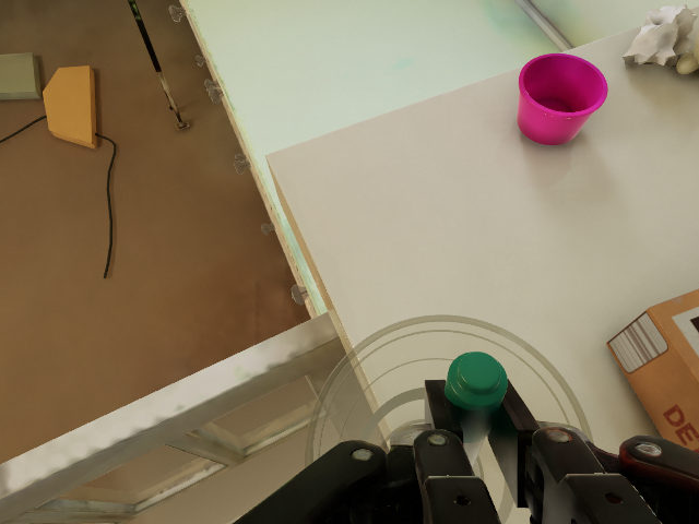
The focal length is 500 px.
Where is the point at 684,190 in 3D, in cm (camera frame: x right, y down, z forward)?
(21.8, -4.7, 31.5)

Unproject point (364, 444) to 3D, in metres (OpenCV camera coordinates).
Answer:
(0.004, 0.043, 0.119)

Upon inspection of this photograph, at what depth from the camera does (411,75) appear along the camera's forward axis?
0.670 m

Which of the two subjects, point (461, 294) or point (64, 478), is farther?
point (64, 478)

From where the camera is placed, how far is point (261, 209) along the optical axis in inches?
65.05

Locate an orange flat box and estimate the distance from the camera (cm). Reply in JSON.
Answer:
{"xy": [83, 130], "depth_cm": 181.5}

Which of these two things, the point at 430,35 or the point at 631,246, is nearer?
the point at 631,246

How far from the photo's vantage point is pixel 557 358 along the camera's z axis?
270 millimetres

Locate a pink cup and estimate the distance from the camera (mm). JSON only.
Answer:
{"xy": [544, 116], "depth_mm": 310}

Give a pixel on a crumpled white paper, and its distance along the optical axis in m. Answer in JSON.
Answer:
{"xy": [652, 40], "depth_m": 0.342}

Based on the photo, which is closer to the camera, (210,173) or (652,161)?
(652,161)

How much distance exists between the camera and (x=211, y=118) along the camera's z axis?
1855mm

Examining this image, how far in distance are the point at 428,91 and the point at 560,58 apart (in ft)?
1.123

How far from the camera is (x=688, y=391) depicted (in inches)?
8.55

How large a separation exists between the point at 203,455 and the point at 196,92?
1.701m

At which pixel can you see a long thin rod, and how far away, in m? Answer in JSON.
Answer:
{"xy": [164, 84], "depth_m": 1.663}

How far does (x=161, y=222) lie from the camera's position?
1.654 meters

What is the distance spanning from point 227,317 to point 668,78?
130.1 centimetres

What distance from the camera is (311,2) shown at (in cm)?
75.1

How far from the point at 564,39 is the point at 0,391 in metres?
1.602

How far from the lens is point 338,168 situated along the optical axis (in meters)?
0.341
